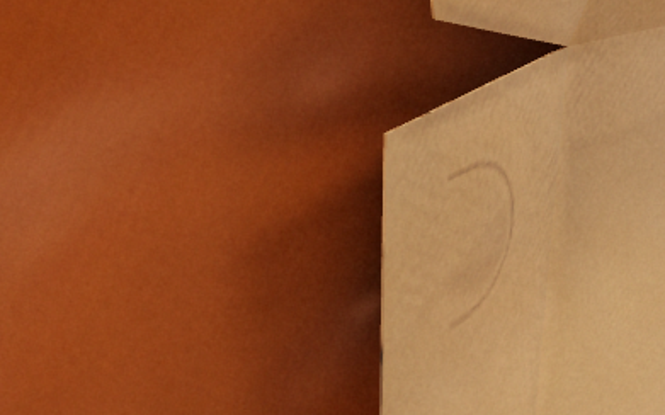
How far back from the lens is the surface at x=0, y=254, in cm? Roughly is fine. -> The camera is 10 centimeters from the surface at x=0, y=254.
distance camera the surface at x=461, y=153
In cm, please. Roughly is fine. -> The camera is 12 centimeters from the surface at x=461, y=153.
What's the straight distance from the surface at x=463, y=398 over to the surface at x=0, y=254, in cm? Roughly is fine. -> I get 6 centimeters.
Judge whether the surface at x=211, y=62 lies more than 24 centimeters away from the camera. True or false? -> false
